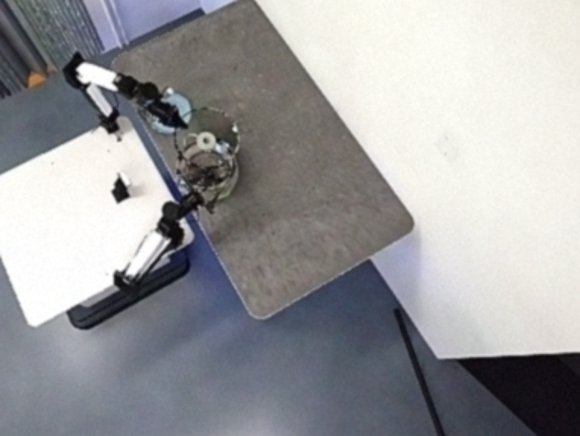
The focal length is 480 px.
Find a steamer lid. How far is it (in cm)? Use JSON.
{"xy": [211, 132], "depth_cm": 174.6}
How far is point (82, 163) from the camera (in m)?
2.06
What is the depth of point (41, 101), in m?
3.04
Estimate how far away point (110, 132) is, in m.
2.09
